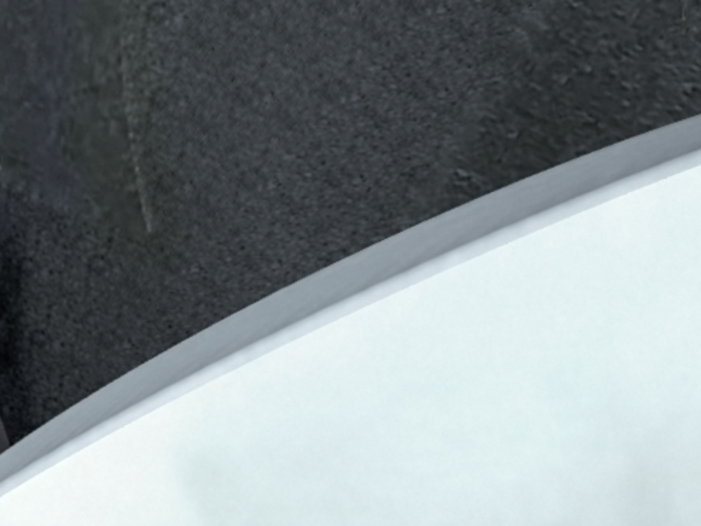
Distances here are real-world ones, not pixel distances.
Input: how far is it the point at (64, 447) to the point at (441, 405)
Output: around 2.6 in
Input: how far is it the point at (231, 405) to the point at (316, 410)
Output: around 0.6 in
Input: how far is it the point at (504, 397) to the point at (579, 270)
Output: around 1.0 in
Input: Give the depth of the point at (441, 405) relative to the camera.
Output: around 4.5 in
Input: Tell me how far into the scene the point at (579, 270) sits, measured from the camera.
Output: around 4.3 in
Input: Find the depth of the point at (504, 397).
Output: around 4.5 in
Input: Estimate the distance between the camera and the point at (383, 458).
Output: around 4.6 in
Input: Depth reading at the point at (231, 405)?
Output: around 4.5 in
